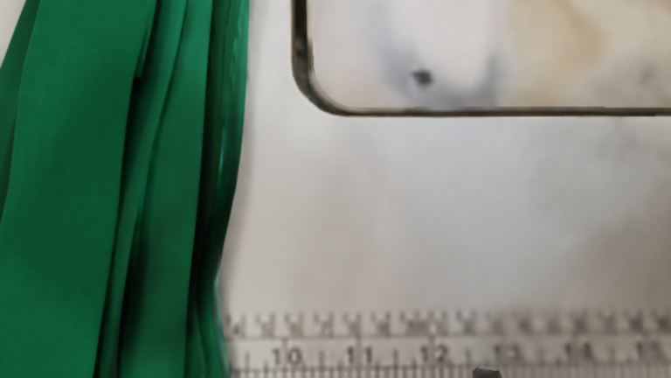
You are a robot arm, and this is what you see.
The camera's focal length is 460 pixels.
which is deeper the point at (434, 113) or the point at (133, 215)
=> The point at (434, 113).
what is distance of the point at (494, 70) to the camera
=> 7 inches.
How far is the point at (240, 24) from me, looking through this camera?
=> 7 inches.
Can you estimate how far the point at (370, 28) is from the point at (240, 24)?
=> 2 inches.
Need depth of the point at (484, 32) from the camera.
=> 7 inches.
